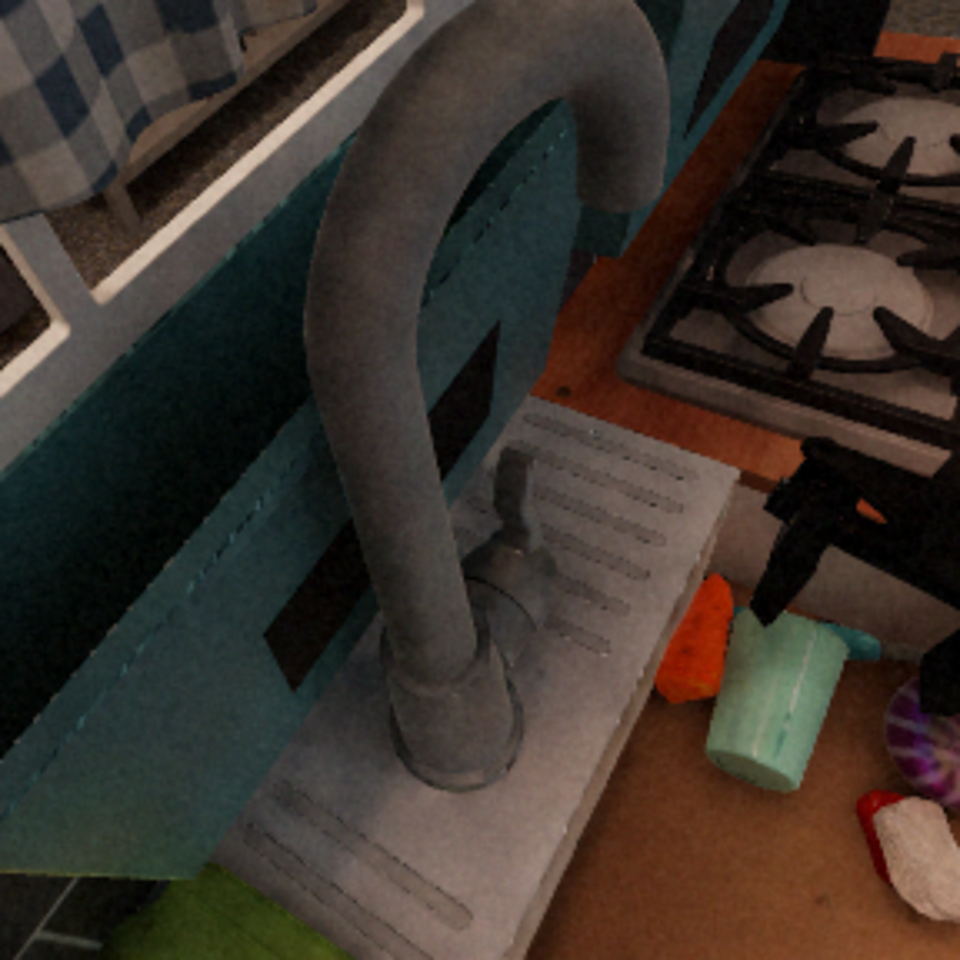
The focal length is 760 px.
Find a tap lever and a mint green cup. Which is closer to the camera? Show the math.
Tap lever: at (515, 578), depth ~ 25.3 cm
Mint green cup: at (781, 678), depth ~ 32.1 cm
Depths: 25.3 < 32.1
Answer: tap lever
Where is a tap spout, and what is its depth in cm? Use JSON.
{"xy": [381, 205], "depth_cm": 11.0}
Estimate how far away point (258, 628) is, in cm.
17.9
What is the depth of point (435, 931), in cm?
25.0
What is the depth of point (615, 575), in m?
0.31
